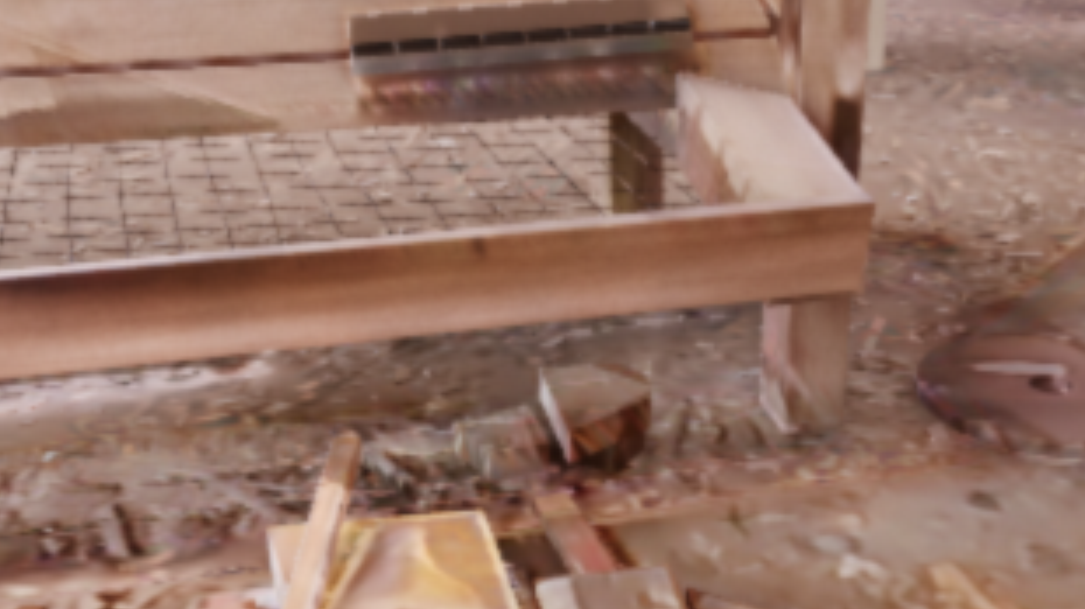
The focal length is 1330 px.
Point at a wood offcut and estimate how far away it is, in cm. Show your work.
Location: (582, 421)
Opposite edges: (546, 414), (650, 409)
Span in the image = √((650 - 546)² + (414 - 409)²) = 104 px
Actual span ≈ 3.6 cm
Depth = focal length × actual span / span in the image = 1330 × 3.6 / 104 = 46.0 cm
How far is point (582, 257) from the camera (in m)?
0.359
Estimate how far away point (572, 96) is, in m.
0.402
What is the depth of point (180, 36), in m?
0.367
